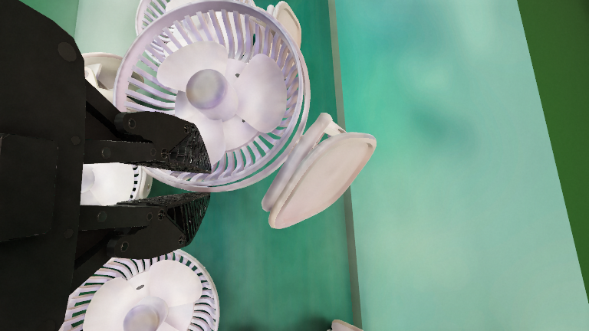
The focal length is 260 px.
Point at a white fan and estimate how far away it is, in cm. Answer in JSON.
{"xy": [193, 72], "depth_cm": 22.4}
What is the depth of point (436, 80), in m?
0.451
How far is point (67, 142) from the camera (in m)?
0.064
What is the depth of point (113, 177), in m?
0.293
